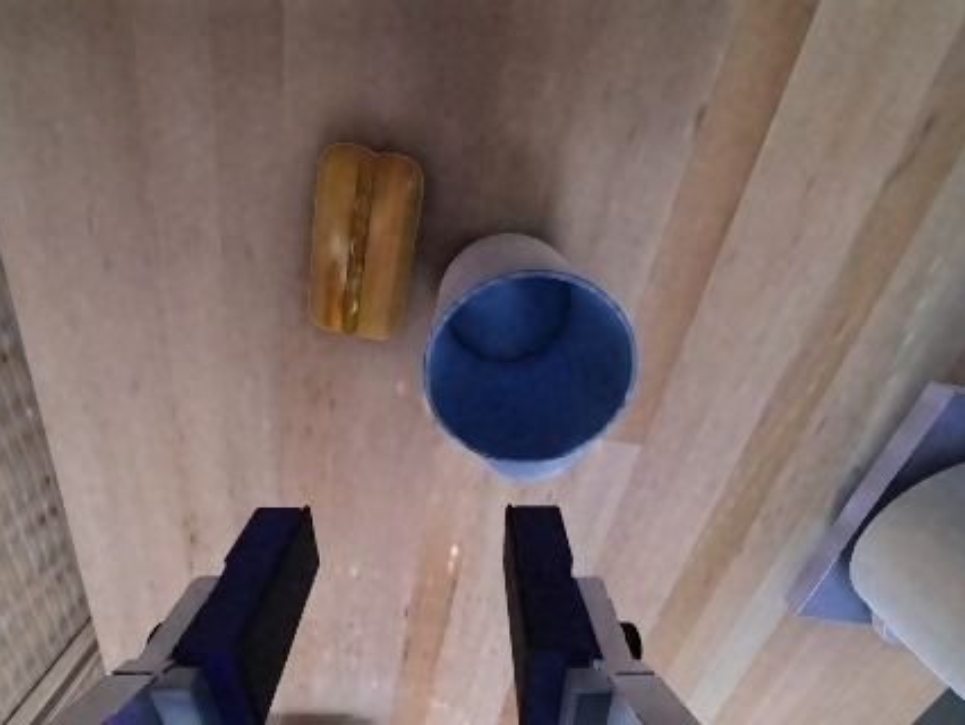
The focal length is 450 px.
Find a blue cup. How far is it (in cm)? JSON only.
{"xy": [513, 390], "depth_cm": 23.5}
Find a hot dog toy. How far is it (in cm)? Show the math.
Location: (372, 223)
Edges: (345, 335), (375, 154)
Size in the image = √((375 − 345)² + (335 − 154)²) = 183 px
Physical size ≈ 9.0 cm
Distance from the camera = focal length × physical size ÷ size in the image = 450 × 9.0 ÷ 183 = 22.1 cm
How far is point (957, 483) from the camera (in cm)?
27.0
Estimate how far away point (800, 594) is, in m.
0.346
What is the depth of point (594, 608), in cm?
7.7
